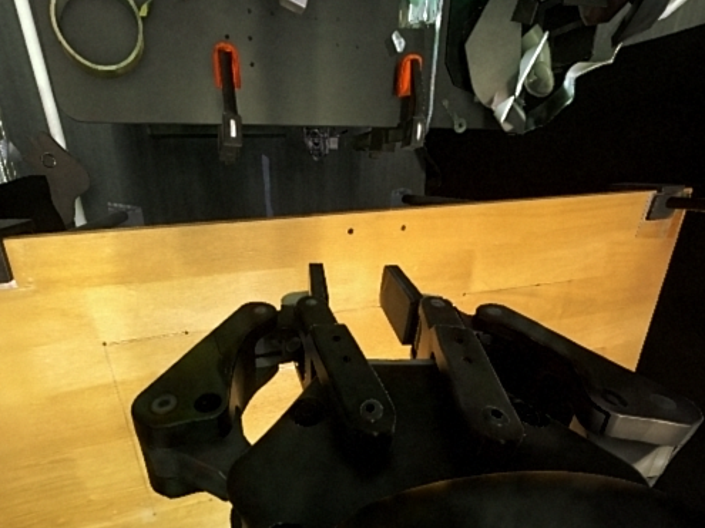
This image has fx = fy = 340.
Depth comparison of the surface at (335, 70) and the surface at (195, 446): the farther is the surface at (335, 70).
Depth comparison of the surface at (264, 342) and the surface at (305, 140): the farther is the surface at (305, 140).
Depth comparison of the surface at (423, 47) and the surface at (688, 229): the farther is the surface at (688, 229).
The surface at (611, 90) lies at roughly eighty-two centimetres from the camera.
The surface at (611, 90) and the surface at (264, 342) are ninety-six centimetres apart.
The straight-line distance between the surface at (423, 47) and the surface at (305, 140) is seventy-nine centimetres.
